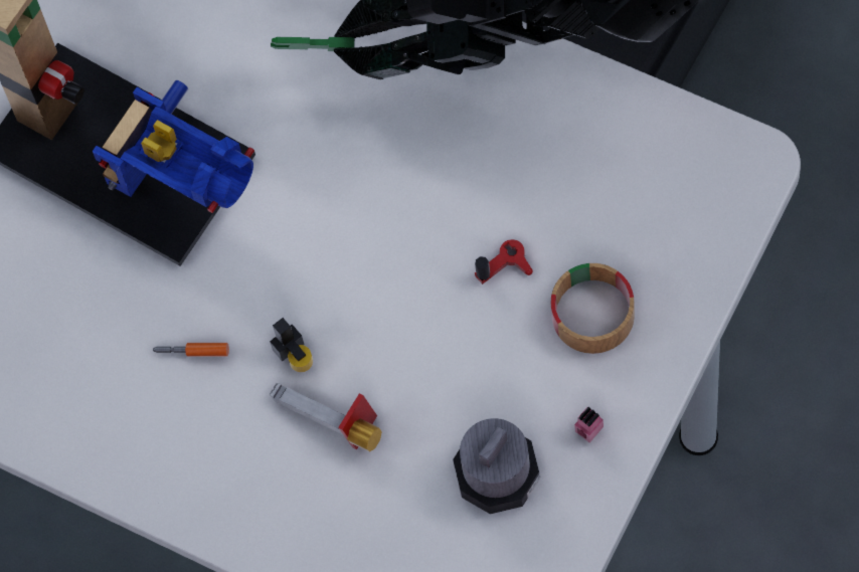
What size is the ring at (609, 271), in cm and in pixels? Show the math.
Actual span ≈ 8.2 cm
Edge pixels: (592, 263), (592, 353)
Apparent span = 353 - 263 = 90 px
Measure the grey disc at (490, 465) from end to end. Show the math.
Actual span ≈ 7.2 cm
Edge pixels: (456, 474), (534, 455)
Apparent span = sqrt((534 - 456)^2 + (474 - 455)^2) = 80 px
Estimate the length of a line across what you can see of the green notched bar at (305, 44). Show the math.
Actual span ≈ 7.8 cm
Edge pixels: (270, 44), (355, 44)
Apparent span = 355 - 270 = 85 px
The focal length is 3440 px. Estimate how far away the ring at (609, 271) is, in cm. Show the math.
Depth = focal length * actual span / apparent span = 3440 * 8.2 / 90 = 313.4 cm
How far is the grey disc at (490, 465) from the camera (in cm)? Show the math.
Depth = focal length * actual span / apparent span = 3440 * 7.2 / 80 = 309.6 cm
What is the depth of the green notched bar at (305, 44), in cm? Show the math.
Depth = focal length * actual span / apparent span = 3440 * 7.8 / 85 = 315.7 cm
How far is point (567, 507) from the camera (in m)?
3.061
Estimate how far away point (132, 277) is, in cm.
318.2
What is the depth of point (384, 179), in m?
3.198
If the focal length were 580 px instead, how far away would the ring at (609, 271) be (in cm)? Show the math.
Depth = focal length * actual span / apparent span = 580 * 8.2 / 90 = 52.8 cm
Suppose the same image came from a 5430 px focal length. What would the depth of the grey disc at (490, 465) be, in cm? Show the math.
Depth = focal length * actual span / apparent span = 5430 * 7.2 / 80 = 488.7 cm
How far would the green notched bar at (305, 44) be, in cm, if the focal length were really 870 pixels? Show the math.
Depth = focal length * actual span / apparent span = 870 * 7.8 / 85 = 79.8 cm
